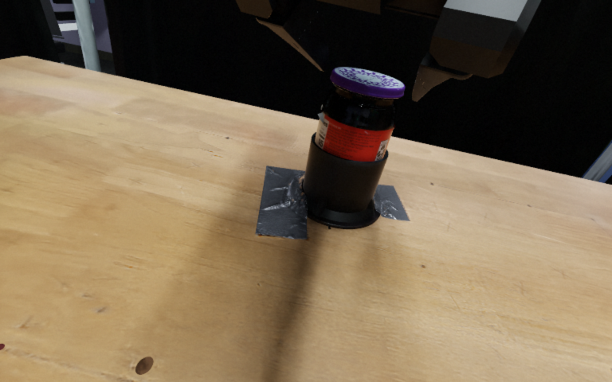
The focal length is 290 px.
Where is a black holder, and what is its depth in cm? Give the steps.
Position in the image: (336, 178)
Edges: (304, 176), (375, 191)
Size in pixels = sqrt((375 - 304)^2 + (191 - 176)^2) = 73 px
Physical size: about 7.4 cm
Depth = focal length * physical size / size in pixels = 290 * 7.4 / 73 = 29.4 cm
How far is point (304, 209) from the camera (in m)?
0.297
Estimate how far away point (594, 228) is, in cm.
37.7
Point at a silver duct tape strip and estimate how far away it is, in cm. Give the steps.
Position in the image: (279, 216)
Edges: (261, 199), (307, 206)
Size in pixels = sqrt((307 - 261)^2 + (206 - 199)^2) = 47 px
Physical size: about 4.9 cm
Depth = focal length * physical size / size in pixels = 290 * 4.9 / 47 = 30.2 cm
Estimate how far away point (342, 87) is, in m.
0.244
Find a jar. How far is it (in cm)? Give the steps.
Position in the image: (351, 119)
Edges: (318, 115), (392, 134)
Size in pixels = sqrt((392 - 318)^2 + (134 - 115)^2) = 76 px
Physical size: about 6.9 cm
Depth = focal length * physical size / size in pixels = 290 * 6.9 / 76 = 26.3 cm
